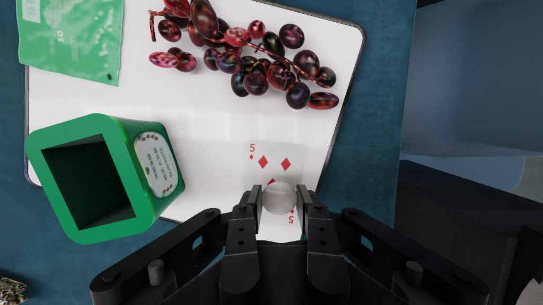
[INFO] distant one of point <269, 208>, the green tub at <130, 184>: Point <269, 208>.
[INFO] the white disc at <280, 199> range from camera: 15.1 centimetres.
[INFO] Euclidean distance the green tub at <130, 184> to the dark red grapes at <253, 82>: 10.7 centimetres.
